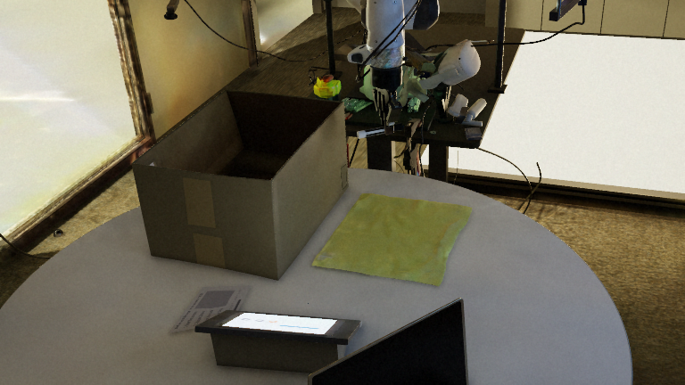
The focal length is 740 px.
Query: Can you tell me whether the spot at pixel 90,372 or the yellow towel at 415,244 is closer to the camera?
Result: spot at pixel 90,372
Query: Depth to the cardboard box at 248,197, please. Measure in metres. Number only.
Result: 1.64
Query: In terms of depth, which comes first from the camera: the spot at pixel 499,3 or the spot at pixel 562,314?
Result: spot at pixel 562,314
